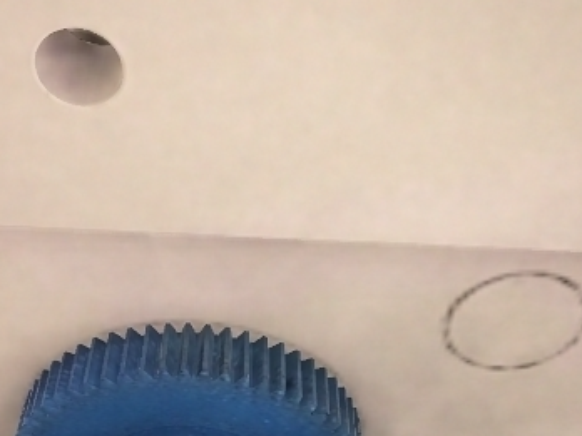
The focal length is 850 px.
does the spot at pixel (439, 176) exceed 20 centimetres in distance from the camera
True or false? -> False
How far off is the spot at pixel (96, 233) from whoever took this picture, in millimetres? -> Close to 123 millimetres.
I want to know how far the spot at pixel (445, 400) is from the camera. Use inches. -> Maybe 5.9 inches.
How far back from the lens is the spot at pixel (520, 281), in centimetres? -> Close to 13.1 centimetres.
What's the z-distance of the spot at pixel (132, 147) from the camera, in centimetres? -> Depth: 9.7 centimetres.
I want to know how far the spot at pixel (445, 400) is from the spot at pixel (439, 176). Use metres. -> 0.062 metres
